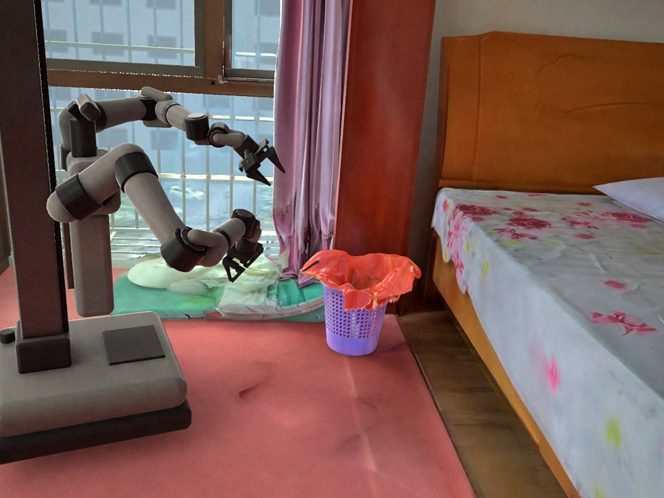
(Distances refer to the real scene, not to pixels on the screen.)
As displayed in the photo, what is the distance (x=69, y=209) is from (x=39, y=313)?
0.356 metres

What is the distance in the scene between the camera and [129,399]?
5.280 feet

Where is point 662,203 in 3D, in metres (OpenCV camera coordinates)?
(1.162, -0.160, 2.240)

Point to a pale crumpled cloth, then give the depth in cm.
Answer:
(251, 291), 252.5 cm

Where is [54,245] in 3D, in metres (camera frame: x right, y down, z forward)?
(-0.695, -0.008, 1.589)

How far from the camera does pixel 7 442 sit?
151.9cm

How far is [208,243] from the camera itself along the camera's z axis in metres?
1.414

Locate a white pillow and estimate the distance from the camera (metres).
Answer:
(645, 194), 2.312 metres

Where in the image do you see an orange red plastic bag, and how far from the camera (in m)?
(393,278), 2.140 m

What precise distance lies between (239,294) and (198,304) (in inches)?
6.33

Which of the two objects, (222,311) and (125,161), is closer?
(125,161)

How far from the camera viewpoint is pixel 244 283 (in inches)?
100.96

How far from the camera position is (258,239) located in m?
1.760

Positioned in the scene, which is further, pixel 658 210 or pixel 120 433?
pixel 658 210

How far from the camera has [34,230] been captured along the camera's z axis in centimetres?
155.8

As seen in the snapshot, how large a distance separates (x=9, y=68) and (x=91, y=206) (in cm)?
35.3

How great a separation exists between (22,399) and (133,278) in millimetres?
1093

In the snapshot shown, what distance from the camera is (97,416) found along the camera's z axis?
5.212ft

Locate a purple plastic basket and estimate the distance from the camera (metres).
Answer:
(352, 344), 2.237 metres

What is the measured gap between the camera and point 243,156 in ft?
5.639

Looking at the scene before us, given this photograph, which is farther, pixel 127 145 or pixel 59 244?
pixel 59 244
